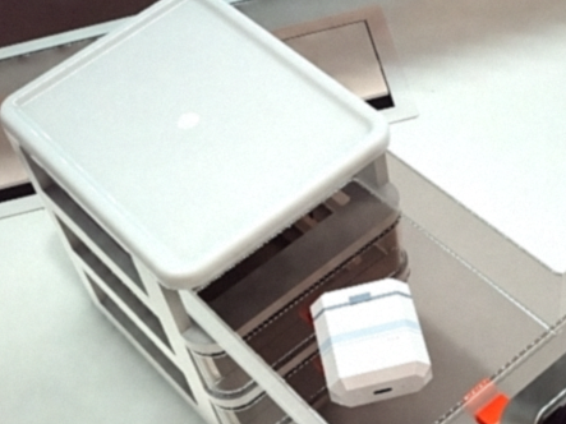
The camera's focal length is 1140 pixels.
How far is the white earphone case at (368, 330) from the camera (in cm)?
53.1
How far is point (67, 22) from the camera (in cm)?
80.3
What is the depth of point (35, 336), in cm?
68.6
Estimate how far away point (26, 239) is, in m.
0.731
